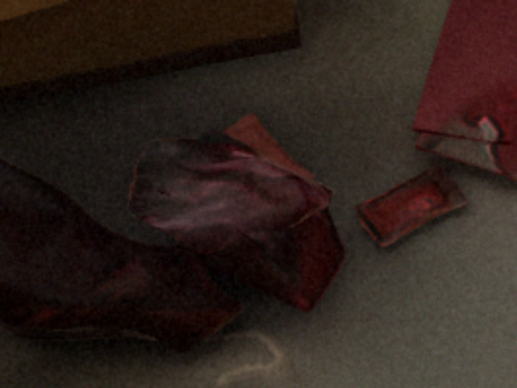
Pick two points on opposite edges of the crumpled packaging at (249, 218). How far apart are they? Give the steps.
Actual size ≈ 21.6 cm
Endpoints: (137, 158), (340, 267)
Size in pixels = √((340 − 137)² + (267 − 158)²) = 230 px
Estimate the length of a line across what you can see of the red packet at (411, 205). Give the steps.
Actual size ≈ 9.9 cm
Endpoints: (364, 229), (456, 183)
Size in pixels = √((456 − 364)² + (229 − 183)²) = 103 px
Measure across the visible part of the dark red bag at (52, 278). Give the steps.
Actual size ≈ 14.0 cm
Endpoints: (21, 340), (87, 211)
Size in pixels = √((87 − 21)² + (340 − 211)²) = 145 px
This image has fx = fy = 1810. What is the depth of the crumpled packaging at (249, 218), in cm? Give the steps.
Depth = focal length × actual size / size in pixels = 1810 × 21.6 / 230 = 170.0 cm
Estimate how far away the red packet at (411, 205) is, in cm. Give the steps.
Depth = focal length × actual size / size in pixels = 1810 × 9.9 / 103 = 174.0 cm
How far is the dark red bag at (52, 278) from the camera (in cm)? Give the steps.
Depth = focal length × actual size / size in pixels = 1810 × 14.0 / 145 = 174.8 cm
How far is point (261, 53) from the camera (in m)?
1.88
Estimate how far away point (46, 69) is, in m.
1.86
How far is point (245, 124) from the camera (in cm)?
181.5
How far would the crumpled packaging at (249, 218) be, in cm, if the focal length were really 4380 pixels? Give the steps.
Depth = focal length × actual size / size in pixels = 4380 × 21.6 / 230 = 411.3 cm
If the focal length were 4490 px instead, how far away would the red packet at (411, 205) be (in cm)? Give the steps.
Depth = focal length × actual size / size in pixels = 4490 × 9.9 / 103 = 431.6 cm
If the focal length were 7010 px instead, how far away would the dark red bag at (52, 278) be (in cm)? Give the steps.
Depth = focal length × actual size / size in pixels = 7010 × 14.0 / 145 = 676.8 cm
